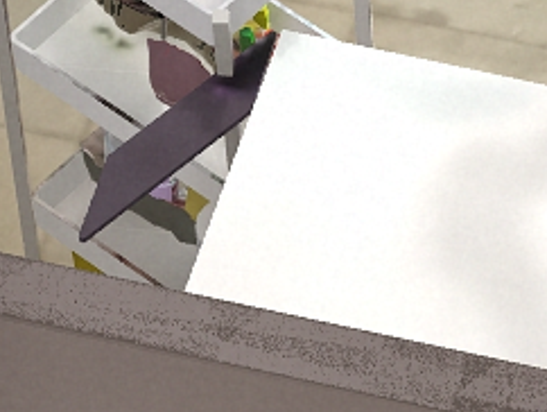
Compare the depth of pixel (1,247) and pixel (100,189); which is closer to the camera?
Answer: pixel (100,189)
Which has the lower depth value, pixel (231,89) or pixel (383,44)?
Answer: pixel (231,89)
How far is pixel (511,71) from pixel (100,189)?
Answer: 146 centimetres
Tell me how far into the scene pixel (177,150) sits, measured from the camera.
Answer: 469 centimetres
For this image, determine the depth of pixel (218,118).
Answer: 471 centimetres
what is distance of pixel (511,71) to the camera
Answer: 603 centimetres
